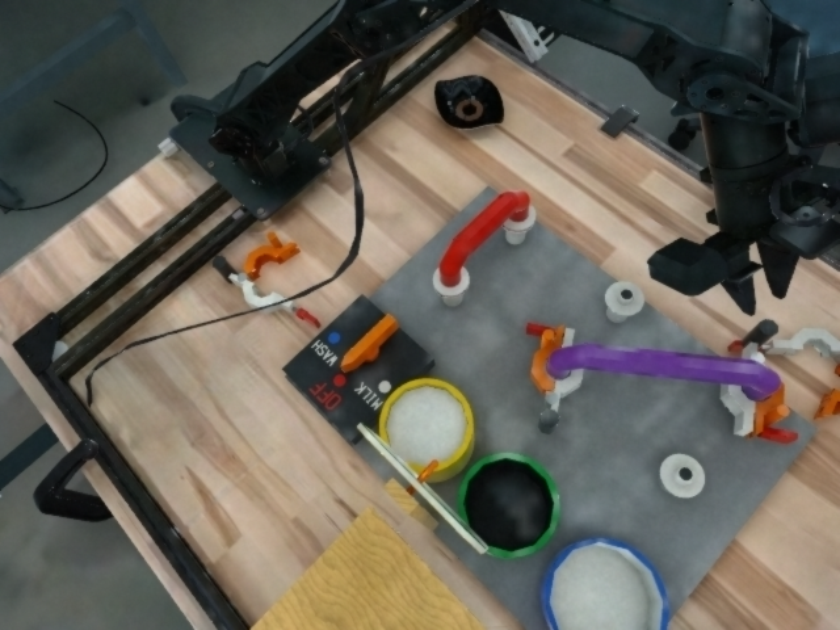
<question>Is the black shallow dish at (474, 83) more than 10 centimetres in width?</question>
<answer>no</answer>
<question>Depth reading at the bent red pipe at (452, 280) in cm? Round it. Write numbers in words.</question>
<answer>sixty-three centimetres</answer>
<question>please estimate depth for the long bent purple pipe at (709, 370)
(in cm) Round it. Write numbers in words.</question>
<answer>fifty-three centimetres</answer>
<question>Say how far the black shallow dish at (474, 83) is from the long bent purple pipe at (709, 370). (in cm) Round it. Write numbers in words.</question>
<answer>fifty centimetres</answer>
